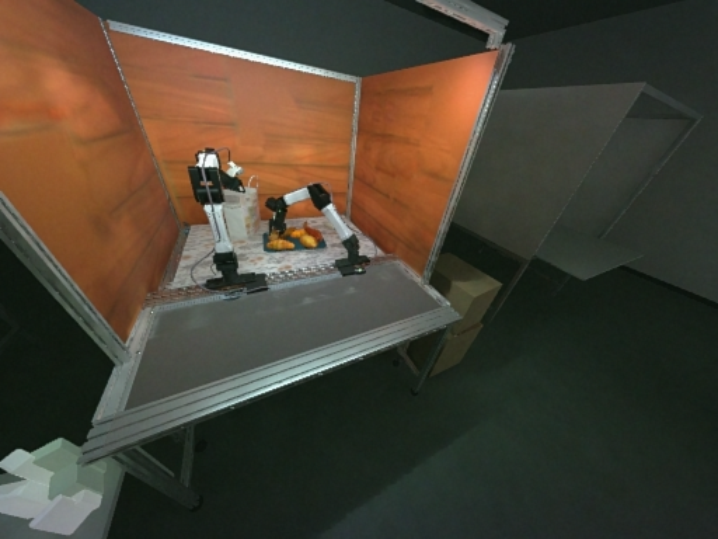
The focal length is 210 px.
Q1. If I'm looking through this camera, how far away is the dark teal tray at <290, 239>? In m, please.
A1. Judging by eye, the dark teal tray at <290, 239> is 1.42 metres from the camera.

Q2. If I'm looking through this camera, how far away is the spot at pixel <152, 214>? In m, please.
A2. Judging by eye, the spot at pixel <152, 214> is 1.07 metres from the camera.

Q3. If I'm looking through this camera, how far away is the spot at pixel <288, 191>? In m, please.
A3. Judging by eye, the spot at pixel <288, 191> is 1.64 metres from the camera.

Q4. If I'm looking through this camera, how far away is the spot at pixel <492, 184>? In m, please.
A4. Judging by eye, the spot at pixel <492, 184> is 1.78 metres from the camera.

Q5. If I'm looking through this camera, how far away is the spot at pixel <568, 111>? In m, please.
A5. Judging by eye, the spot at pixel <568, 111> is 1.31 metres from the camera.

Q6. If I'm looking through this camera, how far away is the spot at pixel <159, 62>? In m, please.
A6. Judging by eye, the spot at pixel <159, 62> is 1.06 metres from the camera.

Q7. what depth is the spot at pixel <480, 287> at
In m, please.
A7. Measured from the camera, the spot at pixel <480, 287> is 1.22 metres away.

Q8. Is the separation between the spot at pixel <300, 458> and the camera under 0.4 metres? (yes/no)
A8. no

